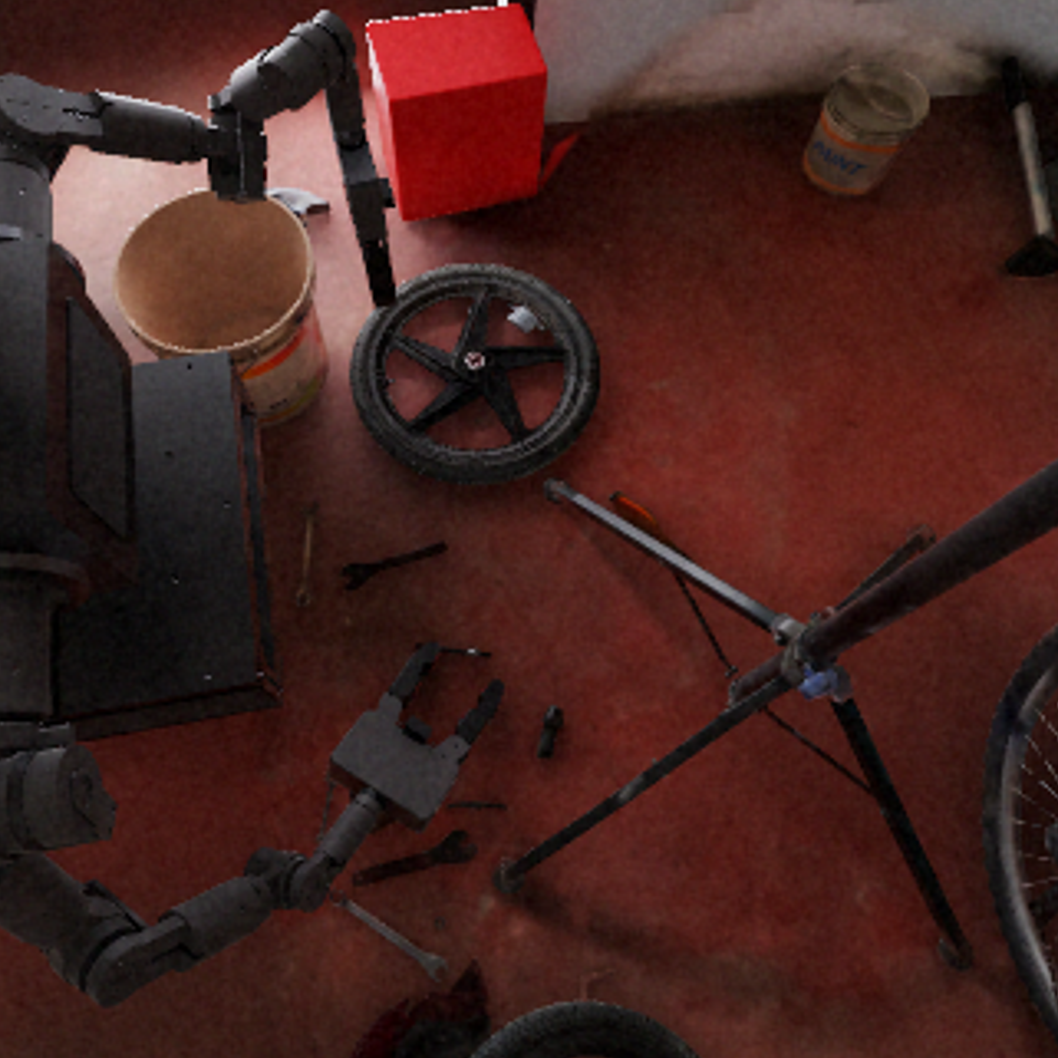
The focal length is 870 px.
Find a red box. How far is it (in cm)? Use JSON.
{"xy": [459, 70], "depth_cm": 163.3}
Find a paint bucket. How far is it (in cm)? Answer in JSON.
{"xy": [838, 149], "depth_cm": 183.4}
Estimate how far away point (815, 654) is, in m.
1.12
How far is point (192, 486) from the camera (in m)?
1.24
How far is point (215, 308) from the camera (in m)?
1.78
